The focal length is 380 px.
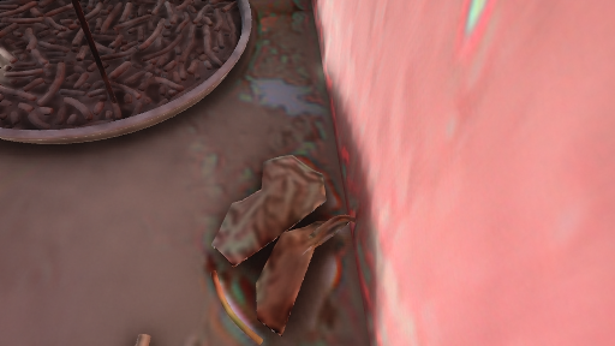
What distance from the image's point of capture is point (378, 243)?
0.117 meters

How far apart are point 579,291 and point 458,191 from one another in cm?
2.9

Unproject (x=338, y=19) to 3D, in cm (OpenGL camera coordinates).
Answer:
(1.3, 6.7, -16.7)

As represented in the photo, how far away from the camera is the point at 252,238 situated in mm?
135

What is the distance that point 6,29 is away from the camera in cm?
18.0

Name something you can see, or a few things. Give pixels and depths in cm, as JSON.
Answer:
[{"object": "thin brown strip", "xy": [102, 71], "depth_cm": 15.5}, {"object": "brown leaf", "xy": [273, 206], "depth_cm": 14.3}]

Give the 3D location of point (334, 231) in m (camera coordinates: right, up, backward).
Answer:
(0.010, -0.021, -0.139)

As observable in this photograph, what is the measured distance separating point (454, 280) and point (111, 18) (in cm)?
20.4

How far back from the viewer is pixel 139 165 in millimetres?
157

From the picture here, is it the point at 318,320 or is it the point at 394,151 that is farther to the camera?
the point at 318,320

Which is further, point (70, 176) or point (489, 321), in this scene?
point (70, 176)

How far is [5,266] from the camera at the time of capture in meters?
0.129

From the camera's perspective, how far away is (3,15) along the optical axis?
0.612ft

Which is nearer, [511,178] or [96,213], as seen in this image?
[511,178]

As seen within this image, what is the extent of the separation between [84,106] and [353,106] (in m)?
0.111

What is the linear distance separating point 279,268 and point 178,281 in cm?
3.6

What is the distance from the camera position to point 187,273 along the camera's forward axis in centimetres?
13.3

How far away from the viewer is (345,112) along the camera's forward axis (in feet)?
0.511
